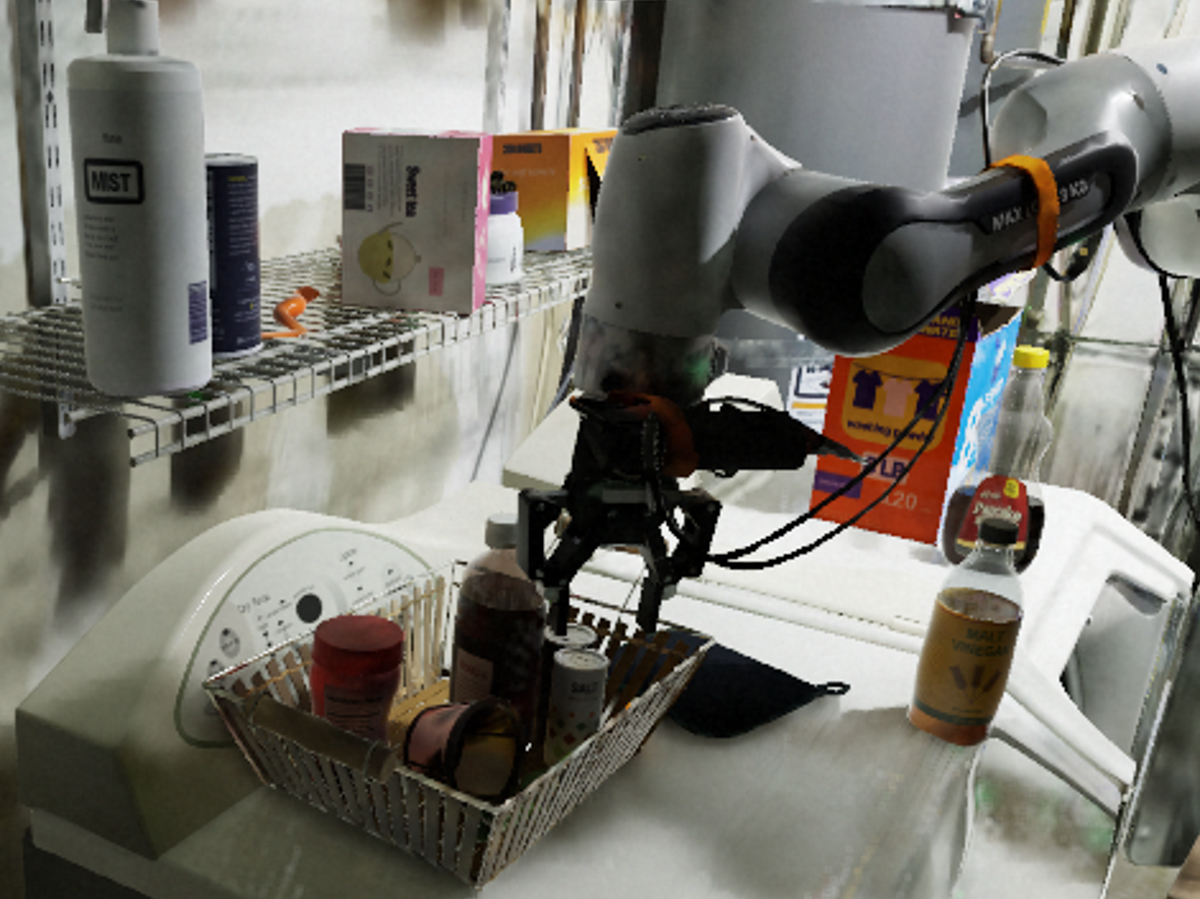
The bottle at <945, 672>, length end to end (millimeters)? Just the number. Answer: 172
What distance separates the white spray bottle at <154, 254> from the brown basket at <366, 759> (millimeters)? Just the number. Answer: 333
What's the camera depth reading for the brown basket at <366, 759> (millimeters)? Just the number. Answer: 779
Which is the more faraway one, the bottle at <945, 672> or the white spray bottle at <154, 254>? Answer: bottle
